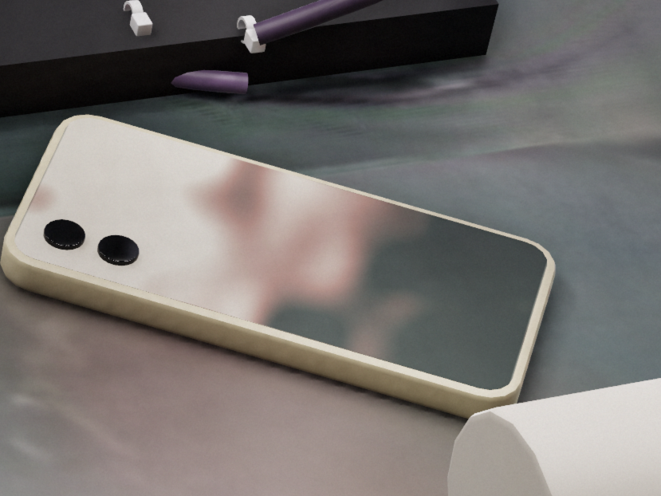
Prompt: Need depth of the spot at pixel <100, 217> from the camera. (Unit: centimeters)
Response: 117.3 centimetres.

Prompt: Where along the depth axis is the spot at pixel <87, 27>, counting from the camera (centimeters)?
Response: 122.5 centimetres.

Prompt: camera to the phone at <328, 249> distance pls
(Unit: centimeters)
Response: 118.0 centimetres.

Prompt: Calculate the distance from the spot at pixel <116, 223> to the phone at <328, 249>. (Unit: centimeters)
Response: 6.1 centimetres.

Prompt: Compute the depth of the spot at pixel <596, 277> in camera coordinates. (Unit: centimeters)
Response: 121.0 centimetres.

